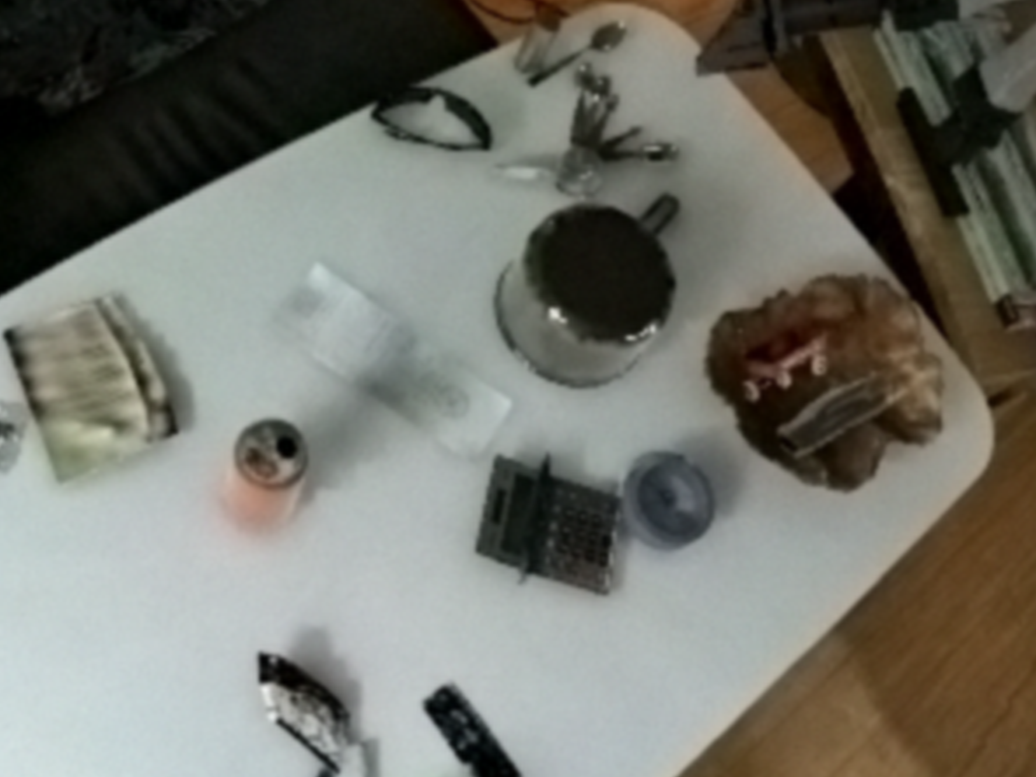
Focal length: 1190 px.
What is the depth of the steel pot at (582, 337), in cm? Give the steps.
Actual span ≈ 18.7 cm
Edges: (586, 203), (586, 387)
Span in pixels = 387 − 203 = 184 px
Distance from the camera = focal length × actual span / span in pixels = 1190 × 18.7 / 184 = 120.9 cm
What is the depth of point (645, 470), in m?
1.186
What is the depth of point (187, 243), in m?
1.120
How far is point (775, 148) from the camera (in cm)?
145.4
